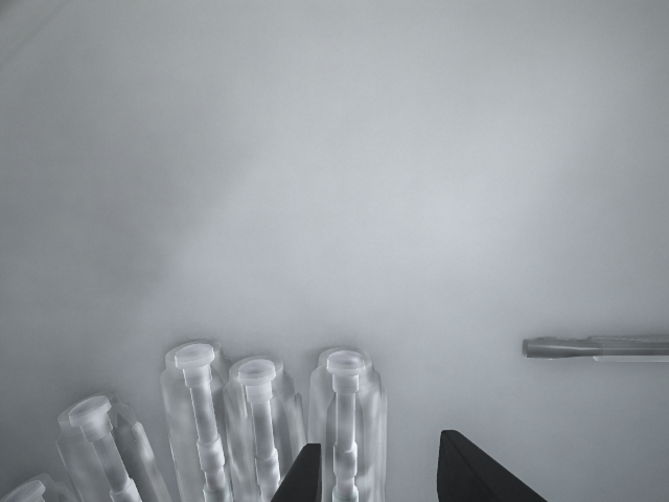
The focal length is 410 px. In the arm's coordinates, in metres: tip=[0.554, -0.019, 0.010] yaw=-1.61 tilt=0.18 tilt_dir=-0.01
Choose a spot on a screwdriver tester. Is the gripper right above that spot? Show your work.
Screwdriver tester: pixel (91, 454)
Spot straight below the gripper: (373, 428)
Gap right in the picture ≈ -0.063 m
Gap up in the picture ≈ -0.005 m
Picture right, in the arm's axes = (cos(yaw), sin(yaw)) = (cos(-1.61), sin(-1.61)) = (-0.039, -0.999)
Picture up, in the arm's axes = (-sin(yaw), cos(yaw)) = (0.999, -0.039)
Move = gap right * picture right + gap up * picture up = -0.063 * (-0.039, -0.999) + (-0.005) * (0.999, -0.039) = (-0.003, 0.063) m
Goal = tip + move = (0.554, -0.019) + (-0.003, 0.063) = (0.551, 0.044) m
Length of the move = sqrt((-0.003)^2 + 0.063^2) = 0.063 m
Lined up (within 0.02 m)? 0.063 >= 0.02, so no
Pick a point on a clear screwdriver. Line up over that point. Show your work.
Clear screwdriver: pixel (656, 352)
Spot straight below the gripper: (373, 428)
Gap right in the picture ≈ 0.068 m
Gap up in the picture ≈ 0.015 m
Picture right, in the arm's axes = (cos(yaw), sin(yaw)) = (cos(-1.61), sin(-1.61)) = (-0.039, -0.999)
Picture up, in the arm's axes = (-sin(yaw), cos(yaw)) = (0.999, -0.039)
Move = gap right * picture right + gap up * picture up = 0.068 * (-0.039, -0.999) + 0.015 * (0.999, -0.039) = (0.012, -0.069) m
Goal = tip + move = (0.554, -0.019) + (0.012, -0.069) = (0.566, -0.088) m
Length of the move = sqrt(0.012^2 + (-0.069)^2) = 0.070 m
Lined up to begin with (within 0.02 m)? 0.070 >= 0.02, so no
